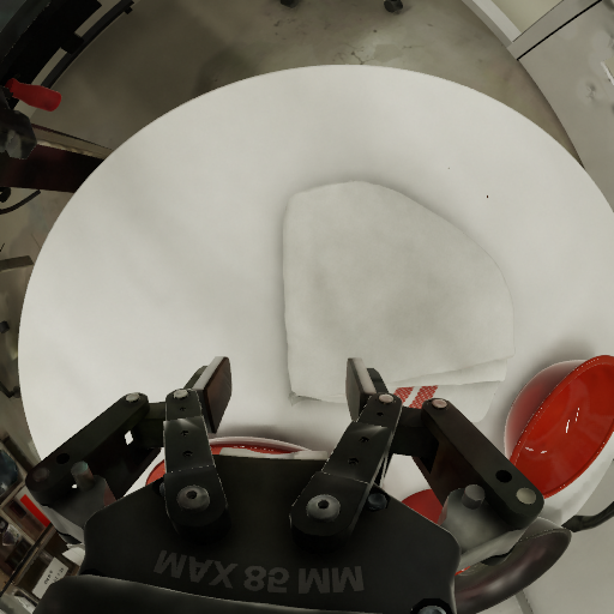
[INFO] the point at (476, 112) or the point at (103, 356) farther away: point at (103, 356)
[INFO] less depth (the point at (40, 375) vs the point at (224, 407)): point at (224, 407)
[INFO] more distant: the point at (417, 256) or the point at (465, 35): point at (465, 35)
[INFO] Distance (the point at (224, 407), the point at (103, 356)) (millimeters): 187
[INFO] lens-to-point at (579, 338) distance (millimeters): 225
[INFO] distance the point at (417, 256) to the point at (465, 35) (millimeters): 1278
